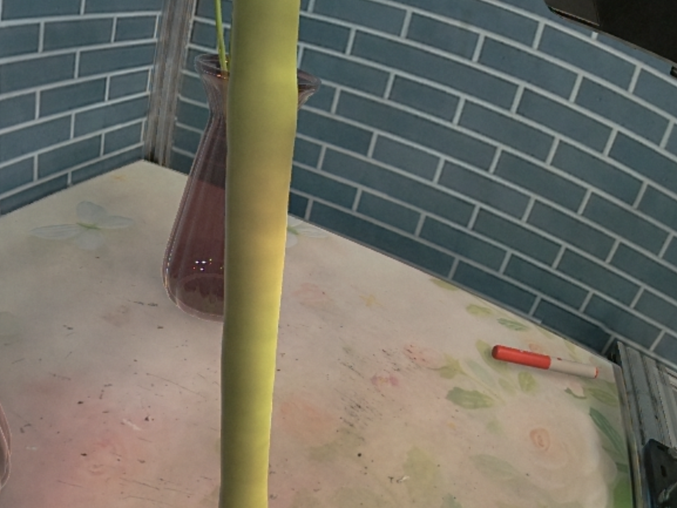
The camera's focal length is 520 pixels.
Estimate depth: the surface at <468, 128>.
a) 1018 millimeters
b) 630 millimeters
Answer: b
What distance is there between the surface at <421, 454> and the surface at <151, 442>?
a) 202 millimeters
b) 967 millimeters
c) 442 millimeters
d) 92 millimeters
Answer: a
Which one is more distant from the lens: the surface at <515, 90> or the surface at <567, 15>?
a) the surface at <515, 90>
b) the surface at <567, 15>
Answer: a
Say how much deeper the surface at <401, 238> sits than the surface at <1, 259>.
a) 128 millimeters
b) 287 millimeters
c) 431 millimeters
d) 192 millimeters
Answer: b
Tell me how far into the scene the surface at <421, 454> sits, measured from the camera.
a) 380 millimeters
b) 734 millimeters
Answer: a
Say the depth of the surface at <151, 442>.
a) 1109 millimeters
b) 315 millimeters
c) 2082 millimeters
d) 591 millimeters
Answer: b
